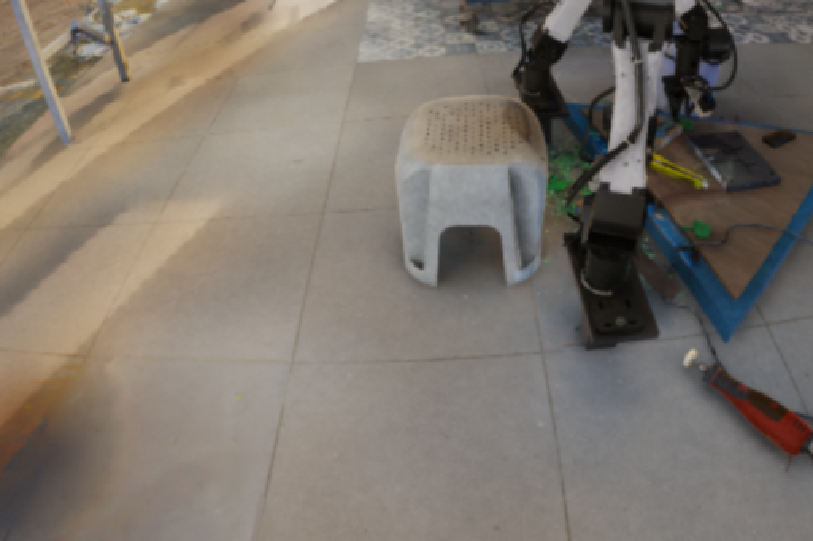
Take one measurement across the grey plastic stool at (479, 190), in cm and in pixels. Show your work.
Actual span ~ 25.1 cm
Edge pixels: (397, 190), (546, 190)
Span in pixels = 546 - 397 = 149 px
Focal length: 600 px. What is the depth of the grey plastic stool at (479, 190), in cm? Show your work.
Depth = focal length * actual span / span in pixels = 600 * 25.1 / 149 = 101.1 cm
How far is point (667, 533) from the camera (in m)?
0.59
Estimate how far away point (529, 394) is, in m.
0.82
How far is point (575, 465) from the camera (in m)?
0.71
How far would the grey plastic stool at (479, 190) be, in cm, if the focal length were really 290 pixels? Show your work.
Depth = focal length * actual span / span in pixels = 290 * 25.1 / 149 = 48.9 cm
